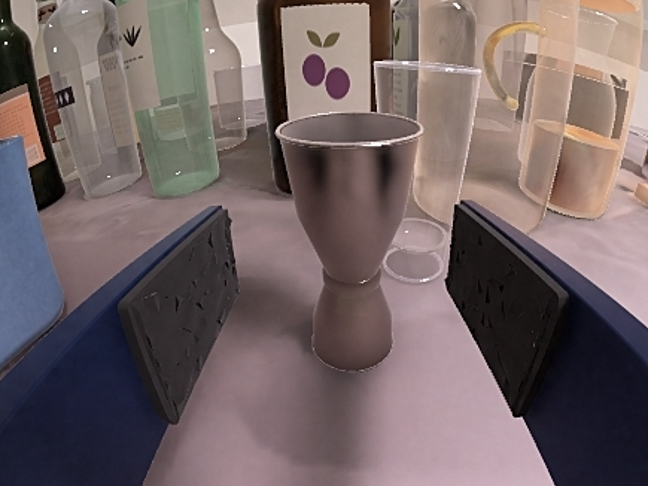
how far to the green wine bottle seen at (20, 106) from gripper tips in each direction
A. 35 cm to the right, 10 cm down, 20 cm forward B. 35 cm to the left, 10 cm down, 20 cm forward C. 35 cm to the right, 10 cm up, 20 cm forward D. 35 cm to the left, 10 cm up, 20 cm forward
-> D. 35 cm to the left, 10 cm up, 20 cm forward
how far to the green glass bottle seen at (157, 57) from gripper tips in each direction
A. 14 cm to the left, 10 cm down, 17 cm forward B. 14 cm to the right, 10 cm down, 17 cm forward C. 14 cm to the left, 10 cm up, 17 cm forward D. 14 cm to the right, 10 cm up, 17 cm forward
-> C. 14 cm to the left, 10 cm up, 17 cm forward
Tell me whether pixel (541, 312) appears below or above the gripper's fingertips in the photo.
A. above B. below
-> B. below
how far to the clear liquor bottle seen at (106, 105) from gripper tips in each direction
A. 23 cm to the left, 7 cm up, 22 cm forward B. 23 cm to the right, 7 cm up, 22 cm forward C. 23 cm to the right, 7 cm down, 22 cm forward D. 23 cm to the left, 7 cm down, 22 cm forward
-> A. 23 cm to the left, 7 cm up, 22 cm forward
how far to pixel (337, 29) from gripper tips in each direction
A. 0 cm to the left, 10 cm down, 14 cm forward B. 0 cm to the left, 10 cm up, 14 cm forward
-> B. 0 cm to the left, 10 cm up, 14 cm forward
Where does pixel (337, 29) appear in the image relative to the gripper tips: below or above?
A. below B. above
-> B. above
